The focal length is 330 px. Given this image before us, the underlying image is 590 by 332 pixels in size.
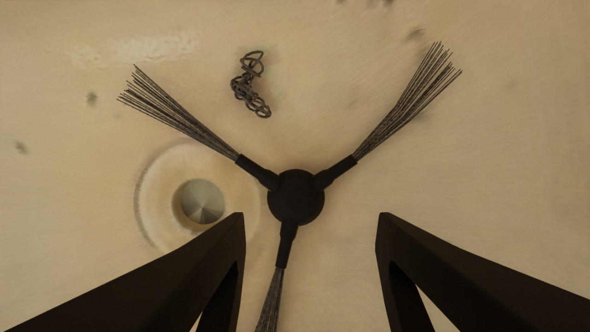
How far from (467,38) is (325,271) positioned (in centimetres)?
12.6

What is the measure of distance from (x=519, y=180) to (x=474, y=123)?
3.4 cm

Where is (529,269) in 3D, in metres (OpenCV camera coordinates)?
(0.108, 0.048, 0.153)

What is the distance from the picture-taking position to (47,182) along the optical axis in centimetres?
16.2

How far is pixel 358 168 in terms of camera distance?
0.159m

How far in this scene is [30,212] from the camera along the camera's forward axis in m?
0.162

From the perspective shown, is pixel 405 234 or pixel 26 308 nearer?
pixel 405 234

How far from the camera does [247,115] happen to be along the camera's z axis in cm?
15.8

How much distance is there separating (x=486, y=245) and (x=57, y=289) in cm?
21.0

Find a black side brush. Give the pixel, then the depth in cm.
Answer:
[291, 201], 14.1 cm

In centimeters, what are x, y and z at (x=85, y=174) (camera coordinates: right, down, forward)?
(-10.3, 0.4, 16.2)

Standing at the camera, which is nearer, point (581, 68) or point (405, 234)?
point (405, 234)

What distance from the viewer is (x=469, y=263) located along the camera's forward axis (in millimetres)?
57

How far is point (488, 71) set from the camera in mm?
149

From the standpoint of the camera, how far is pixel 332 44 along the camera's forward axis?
0.487 ft

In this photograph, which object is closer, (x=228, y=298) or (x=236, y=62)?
(x=228, y=298)

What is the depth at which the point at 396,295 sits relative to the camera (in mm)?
84

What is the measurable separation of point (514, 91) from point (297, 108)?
0.098 meters
